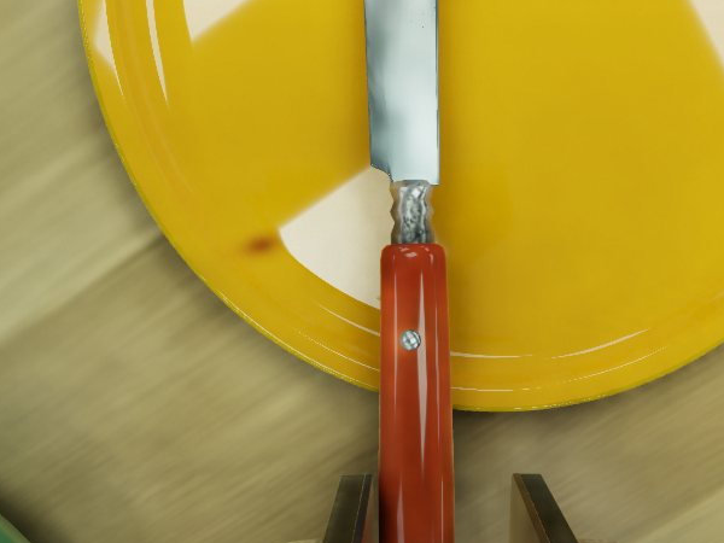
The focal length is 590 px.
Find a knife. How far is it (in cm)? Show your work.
Pixel: (415, 73)
Edges: (380, 314), (448, 312)
Size in the image = sqrt((448 - 380)^2 + (314 - 312)^2) = 68 px
Physical size ≈ 1.5 cm
Distance = focal length * physical size / size in the image = 590 * 1.5 / 68 = 13.0 cm
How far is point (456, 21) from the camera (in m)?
0.13
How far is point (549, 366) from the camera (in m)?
0.14
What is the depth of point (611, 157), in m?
0.14
